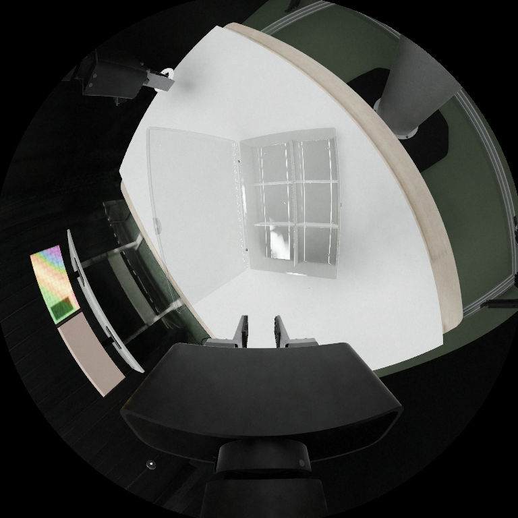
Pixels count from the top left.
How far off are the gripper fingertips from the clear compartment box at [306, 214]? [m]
Approximately 0.158 metres

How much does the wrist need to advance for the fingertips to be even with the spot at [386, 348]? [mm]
Approximately 43 millimetres

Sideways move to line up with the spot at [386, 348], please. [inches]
9.3 inches to the right

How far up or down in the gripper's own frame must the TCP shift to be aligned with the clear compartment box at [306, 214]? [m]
0.131 metres up

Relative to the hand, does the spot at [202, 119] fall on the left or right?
Left

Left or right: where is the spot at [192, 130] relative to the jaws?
Left

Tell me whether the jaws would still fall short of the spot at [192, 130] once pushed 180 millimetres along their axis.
No

